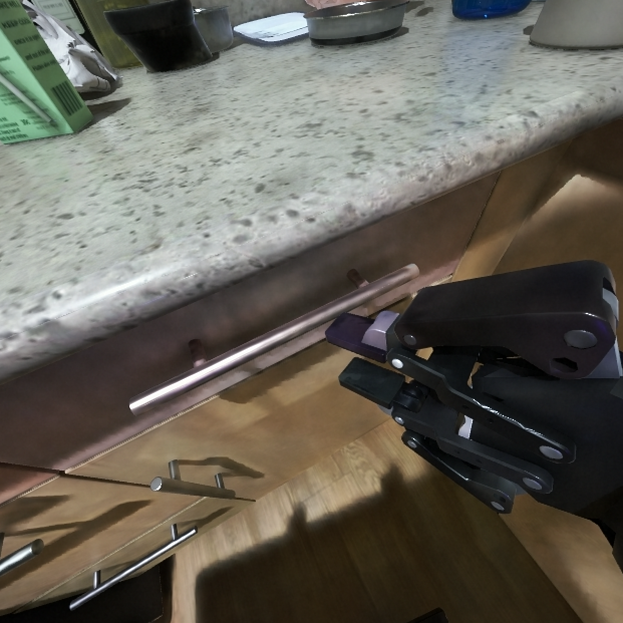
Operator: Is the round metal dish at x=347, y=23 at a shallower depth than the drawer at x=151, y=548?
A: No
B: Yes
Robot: B: Yes
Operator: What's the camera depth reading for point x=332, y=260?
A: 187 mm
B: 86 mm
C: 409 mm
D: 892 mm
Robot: A: 187 mm
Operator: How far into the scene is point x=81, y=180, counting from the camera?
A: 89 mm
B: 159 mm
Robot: B: 159 mm
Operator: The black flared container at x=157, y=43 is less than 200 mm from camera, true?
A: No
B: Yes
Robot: A: No
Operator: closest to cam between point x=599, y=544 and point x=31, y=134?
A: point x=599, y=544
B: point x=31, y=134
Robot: B: point x=31, y=134
